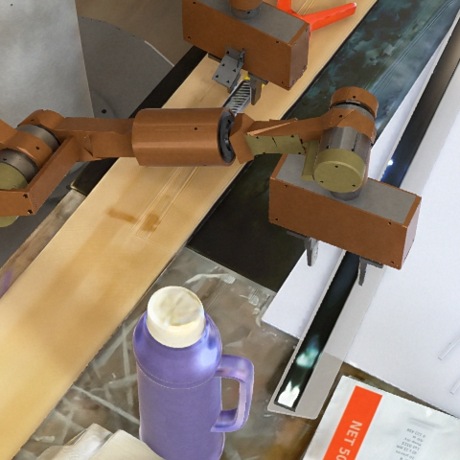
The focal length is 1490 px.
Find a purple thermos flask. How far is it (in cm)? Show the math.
Pixel: (192, 371)
Edge pixels: (138, 384), (252, 384)
Apparent size = 252 - 138 = 114 px
True size ≈ 11.9 cm
Distance = focal length * true size / apparent size = 1490 * 11.9 / 114 = 155.5 cm
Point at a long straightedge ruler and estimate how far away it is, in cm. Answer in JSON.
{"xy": [413, 163], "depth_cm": 189.9}
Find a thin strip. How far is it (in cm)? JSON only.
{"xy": [458, 337], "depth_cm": 175.5}
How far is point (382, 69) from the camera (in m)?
1.996
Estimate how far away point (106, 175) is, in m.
1.895
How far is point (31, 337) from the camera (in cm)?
176.2
